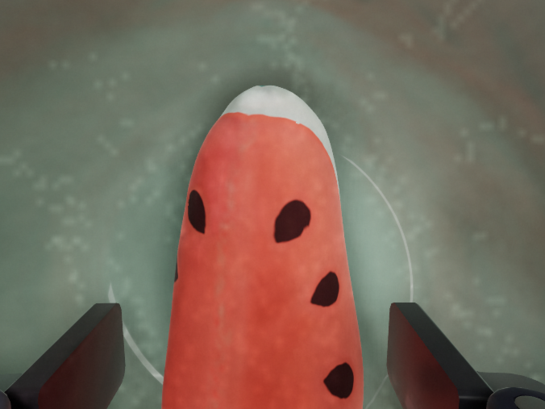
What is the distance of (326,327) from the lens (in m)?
0.095

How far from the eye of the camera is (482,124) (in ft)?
0.268

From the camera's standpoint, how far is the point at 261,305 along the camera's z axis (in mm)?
89

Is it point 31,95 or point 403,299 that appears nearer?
point 31,95

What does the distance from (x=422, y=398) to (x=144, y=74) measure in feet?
0.297

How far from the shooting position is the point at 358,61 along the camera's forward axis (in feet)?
0.282

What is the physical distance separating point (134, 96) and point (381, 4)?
0.195 feet

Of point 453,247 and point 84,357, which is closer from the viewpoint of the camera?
point 84,357

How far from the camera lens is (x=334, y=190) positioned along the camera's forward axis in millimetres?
101

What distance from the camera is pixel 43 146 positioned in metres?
0.091

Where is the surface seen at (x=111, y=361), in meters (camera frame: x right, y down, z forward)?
(-0.038, 0.037, 0.095)

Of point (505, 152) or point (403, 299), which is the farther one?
point (403, 299)

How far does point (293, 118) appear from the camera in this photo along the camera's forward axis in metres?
0.088

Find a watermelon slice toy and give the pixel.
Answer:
(231, 294)

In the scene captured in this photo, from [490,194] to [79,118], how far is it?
0.097m

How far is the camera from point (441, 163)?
101mm

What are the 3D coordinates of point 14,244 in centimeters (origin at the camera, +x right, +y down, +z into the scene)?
(-6.5, 1.0, 10.0)

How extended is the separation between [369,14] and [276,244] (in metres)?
0.048
